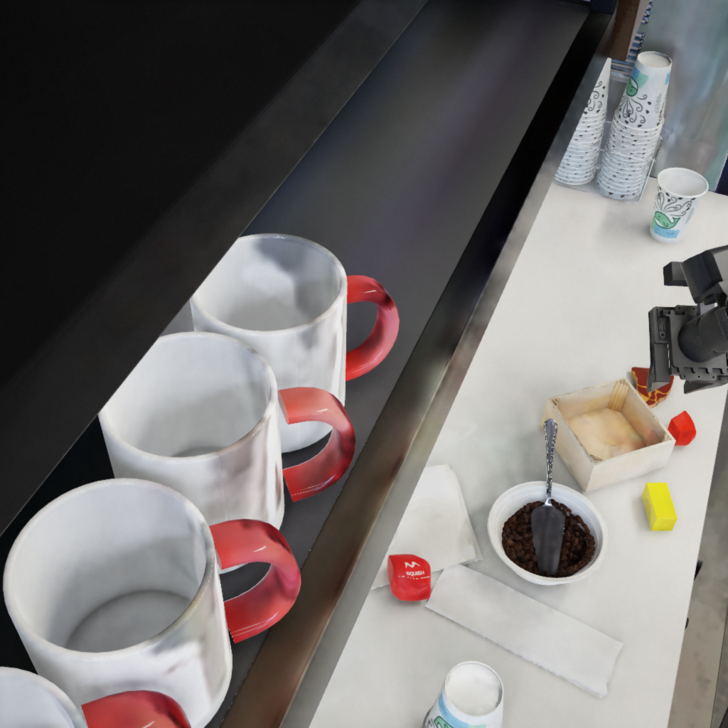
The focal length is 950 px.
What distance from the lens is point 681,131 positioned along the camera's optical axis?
5.856 ft

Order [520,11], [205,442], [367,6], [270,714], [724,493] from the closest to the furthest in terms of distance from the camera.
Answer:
1. [367,6]
2. [270,714]
3. [205,442]
4. [520,11]
5. [724,493]

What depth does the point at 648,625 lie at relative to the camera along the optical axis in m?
1.187

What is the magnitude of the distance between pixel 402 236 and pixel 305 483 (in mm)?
240

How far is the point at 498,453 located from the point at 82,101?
120.2 cm

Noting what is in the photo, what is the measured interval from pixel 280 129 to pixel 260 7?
0.148 ft

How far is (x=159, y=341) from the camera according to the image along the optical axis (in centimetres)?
45.8

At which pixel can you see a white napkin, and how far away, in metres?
(576,660), 1.147 metres

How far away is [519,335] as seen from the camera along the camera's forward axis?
1.548 m

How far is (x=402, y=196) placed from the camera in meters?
0.701

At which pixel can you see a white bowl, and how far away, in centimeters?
(509, 507), 126.0 centimeters

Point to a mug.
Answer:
(94,614)

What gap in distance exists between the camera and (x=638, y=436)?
139.8cm

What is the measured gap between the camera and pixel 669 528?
128.3cm

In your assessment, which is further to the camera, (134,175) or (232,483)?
(232,483)

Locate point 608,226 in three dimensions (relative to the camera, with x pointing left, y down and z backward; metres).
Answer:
(-0.456, -0.256, -1.758)

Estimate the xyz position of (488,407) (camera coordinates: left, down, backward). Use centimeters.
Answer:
(-18.9, 6.6, -143.6)

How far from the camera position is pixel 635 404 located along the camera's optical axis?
1.387 meters

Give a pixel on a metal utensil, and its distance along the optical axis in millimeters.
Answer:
(545, 551), 1230 millimeters

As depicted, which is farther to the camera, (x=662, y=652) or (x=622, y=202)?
(x=622, y=202)

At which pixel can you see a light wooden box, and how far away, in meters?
[626, 446], 1.384 meters

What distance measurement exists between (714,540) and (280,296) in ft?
6.668
